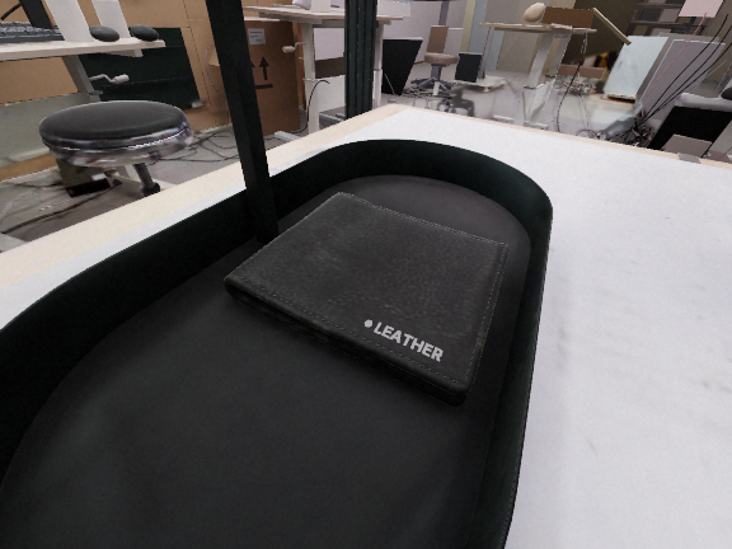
Edge to edge, how wide is the black wallet? Report lengths in inches. No need to be exact.
=> 4
Can you tell how far the black wallet is from the camera? Report lengths in inches. No need to be exact.
=> 6
